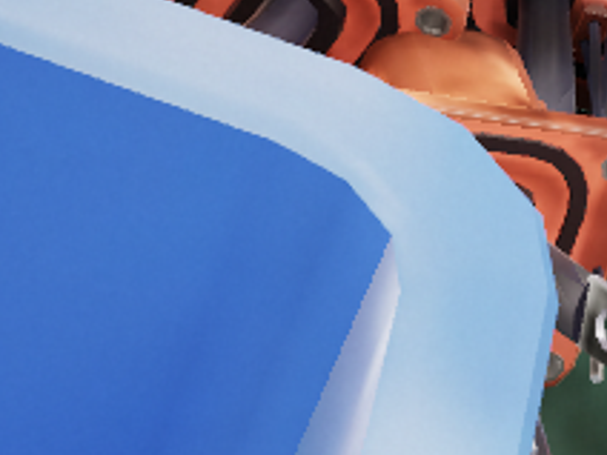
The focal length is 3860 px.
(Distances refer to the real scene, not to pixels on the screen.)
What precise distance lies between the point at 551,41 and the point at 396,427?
284 millimetres

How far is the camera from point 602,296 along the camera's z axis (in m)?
0.445

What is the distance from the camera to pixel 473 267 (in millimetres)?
241

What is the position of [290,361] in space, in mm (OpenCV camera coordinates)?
(-1, 9, 254)

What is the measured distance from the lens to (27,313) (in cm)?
25.8

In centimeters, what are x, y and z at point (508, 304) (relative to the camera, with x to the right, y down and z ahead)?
(1.3, 0.5, 23.9)

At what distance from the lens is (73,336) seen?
0.849 ft

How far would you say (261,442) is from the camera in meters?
0.258

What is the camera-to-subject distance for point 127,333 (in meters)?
0.258

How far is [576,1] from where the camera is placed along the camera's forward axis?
1.707 feet

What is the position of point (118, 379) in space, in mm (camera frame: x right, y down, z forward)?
(-12, 10, 260)

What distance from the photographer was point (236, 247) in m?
0.252

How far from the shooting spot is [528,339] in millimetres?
238
